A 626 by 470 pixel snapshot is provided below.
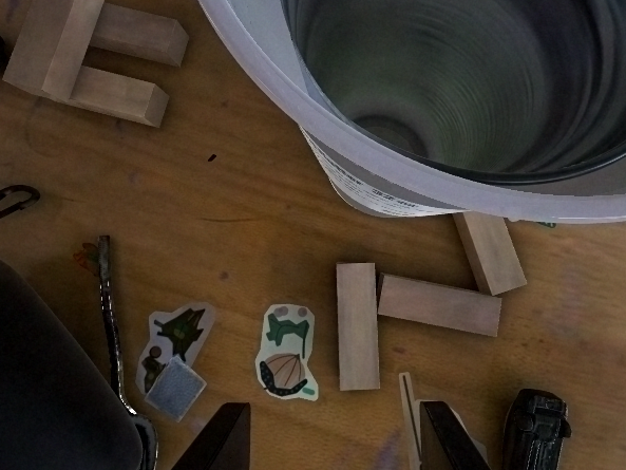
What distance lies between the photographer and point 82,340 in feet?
0.621

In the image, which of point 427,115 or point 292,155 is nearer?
point 427,115

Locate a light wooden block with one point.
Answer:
[352,361]

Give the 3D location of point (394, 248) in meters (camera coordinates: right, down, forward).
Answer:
(0.058, 0.009, 0.166)

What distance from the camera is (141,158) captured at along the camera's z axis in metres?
0.189

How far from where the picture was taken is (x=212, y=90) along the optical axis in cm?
18.4

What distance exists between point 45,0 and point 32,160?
10.0cm

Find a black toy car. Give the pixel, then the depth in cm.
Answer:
[525, 454], 13.6 cm

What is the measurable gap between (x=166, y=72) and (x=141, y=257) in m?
0.132

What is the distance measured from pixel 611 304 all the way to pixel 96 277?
35.1 centimetres

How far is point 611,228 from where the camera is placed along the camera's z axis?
5.83 inches

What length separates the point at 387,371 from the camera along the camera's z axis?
0.541 ft

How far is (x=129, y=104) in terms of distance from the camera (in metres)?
0.174

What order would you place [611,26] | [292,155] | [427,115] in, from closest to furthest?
[611,26] → [427,115] → [292,155]

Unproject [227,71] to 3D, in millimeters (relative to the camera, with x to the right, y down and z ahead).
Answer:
(-59, -120, 183)

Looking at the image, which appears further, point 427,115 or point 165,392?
point 165,392

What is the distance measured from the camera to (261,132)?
0.588ft

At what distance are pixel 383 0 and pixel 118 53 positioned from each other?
0.651ft

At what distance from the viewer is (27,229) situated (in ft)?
0.643
